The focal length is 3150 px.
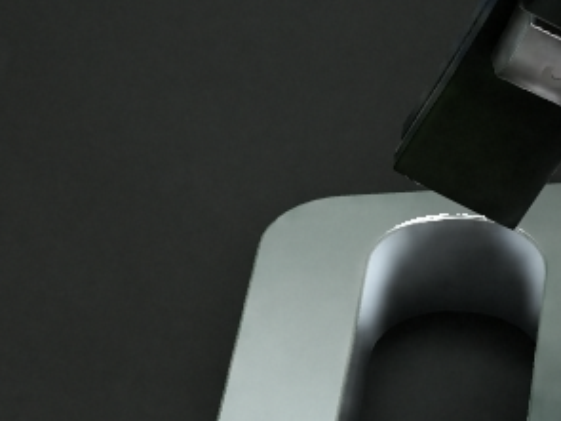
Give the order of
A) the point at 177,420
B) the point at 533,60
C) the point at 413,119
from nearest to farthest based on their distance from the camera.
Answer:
the point at 533,60, the point at 413,119, the point at 177,420

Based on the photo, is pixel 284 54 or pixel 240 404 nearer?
pixel 240 404

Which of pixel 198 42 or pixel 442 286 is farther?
pixel 198 42

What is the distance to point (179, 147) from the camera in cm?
57.7

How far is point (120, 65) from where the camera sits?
1.966ft

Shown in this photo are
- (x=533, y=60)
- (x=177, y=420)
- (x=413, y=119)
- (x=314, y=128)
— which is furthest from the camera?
(x=314, y=128)

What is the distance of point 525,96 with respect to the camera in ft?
1.535

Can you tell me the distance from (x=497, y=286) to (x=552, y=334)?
0.033 m

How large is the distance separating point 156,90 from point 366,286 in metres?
0.095

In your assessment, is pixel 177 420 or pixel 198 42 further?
pixel 198 42

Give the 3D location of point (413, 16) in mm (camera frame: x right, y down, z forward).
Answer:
(26, -38, 610)

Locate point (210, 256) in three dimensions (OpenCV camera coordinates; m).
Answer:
(-0.012, 0.008, 0.551)

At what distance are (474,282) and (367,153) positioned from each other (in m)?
0.052

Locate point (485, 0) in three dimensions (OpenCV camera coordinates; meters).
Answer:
(0.031, -0.031, 0.472)

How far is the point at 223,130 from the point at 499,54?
12.9 centimetres

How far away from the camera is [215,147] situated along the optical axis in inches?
22.71

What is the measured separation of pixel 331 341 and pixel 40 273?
7.2 cm

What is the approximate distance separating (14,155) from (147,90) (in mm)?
31

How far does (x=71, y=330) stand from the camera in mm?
536

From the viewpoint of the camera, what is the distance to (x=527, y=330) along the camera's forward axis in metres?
0.529

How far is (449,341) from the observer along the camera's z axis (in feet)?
1.739

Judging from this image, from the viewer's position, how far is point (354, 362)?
1.645 feet

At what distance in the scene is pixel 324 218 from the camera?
1.718 feet
